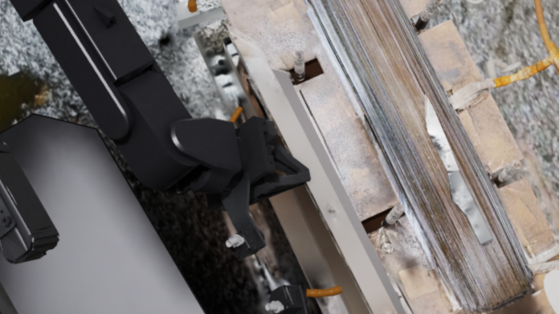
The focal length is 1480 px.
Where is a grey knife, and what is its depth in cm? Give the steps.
Position in the image: (458, 193)
Edges: (424, 116), (483, 244)
Size in pixels = sqrt((483 - 424)^2 + (244 - 116)^2) = 141 px
Actual size ≈ 15.2 cm
Depth = focal length * actual size / size in pixels = 1480 * 15.2 / 141 = 159.5 cm
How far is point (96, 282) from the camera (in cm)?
190.9
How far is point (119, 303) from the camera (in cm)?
190.3
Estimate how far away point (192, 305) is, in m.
1.900
